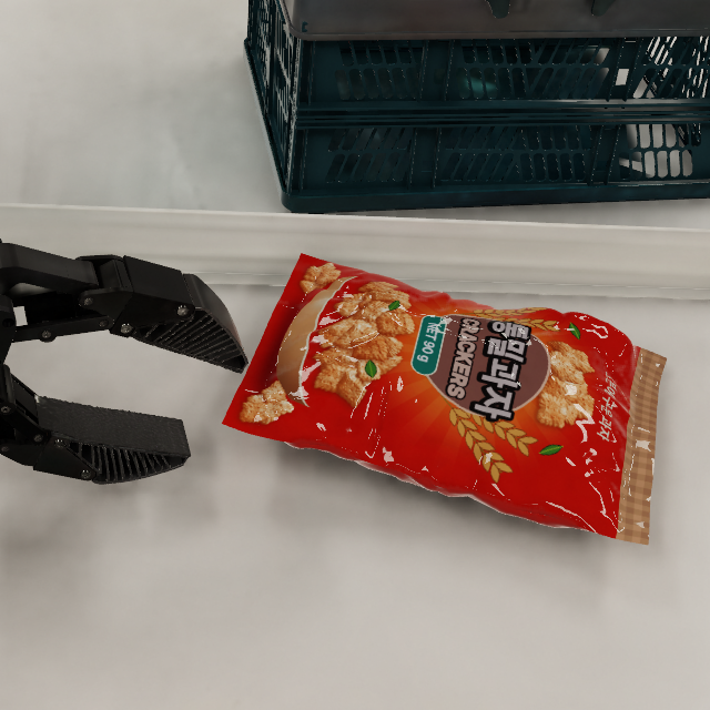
(1) In this picture, how far from the camera is the red-orange snack bag near (533, 434) in millimeters? Reply in plain English.
Solution: The depth is 757 millimeters.
(2) Is pixel (139, 691) less than 1000 millimeters away from where the picture was taken? Return a boolean.
Solution: True
(3) what is distance of pixel (653, 700) to the camera
(in millimeters) Reply in plain English.
Solution: It's 695 millimeters away.
(4) Which is farther out, pixel (257, 526) or pixel (687, 375)? Reply in plain English.
Solution: pixel (687, 375)
(5) Which is further into the scene, pixel (439, 610) or pixel (466, 191)? Reply in plain English.
Solution: Farther: pixel (466, 191)
(6) What's the depth of pixel (377, 280) in this frame in millimeters? Reply in plain English.
Solution: Depth: 847 millimeters.
